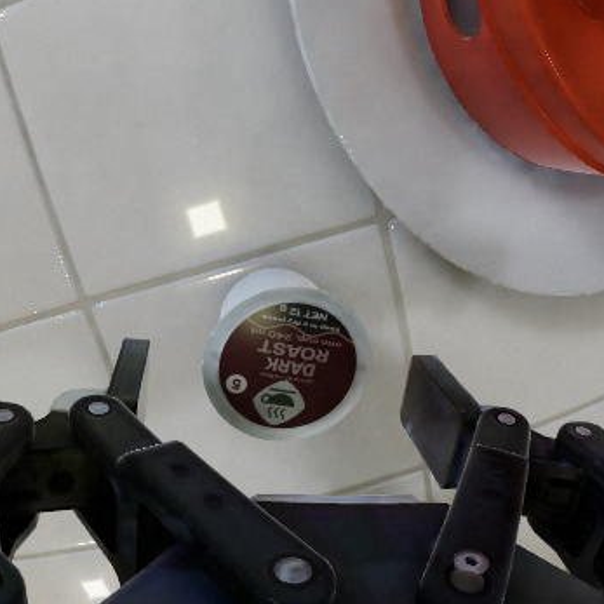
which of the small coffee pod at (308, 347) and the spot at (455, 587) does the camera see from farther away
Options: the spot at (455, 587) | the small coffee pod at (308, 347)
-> the small coffee pod at (308, 347)
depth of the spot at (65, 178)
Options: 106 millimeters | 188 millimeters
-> 188 millimeters
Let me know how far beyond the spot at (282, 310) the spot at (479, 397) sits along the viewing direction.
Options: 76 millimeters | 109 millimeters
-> 76 millimeters
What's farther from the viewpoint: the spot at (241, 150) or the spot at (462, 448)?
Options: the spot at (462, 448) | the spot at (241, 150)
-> the spot at (241, 150)
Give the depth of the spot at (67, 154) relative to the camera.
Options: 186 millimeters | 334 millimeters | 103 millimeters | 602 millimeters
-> 186 millimeters
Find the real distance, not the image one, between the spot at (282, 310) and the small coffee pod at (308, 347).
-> 14 millimeters.
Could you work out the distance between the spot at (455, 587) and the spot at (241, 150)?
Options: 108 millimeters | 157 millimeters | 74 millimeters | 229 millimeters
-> 157 millimeters
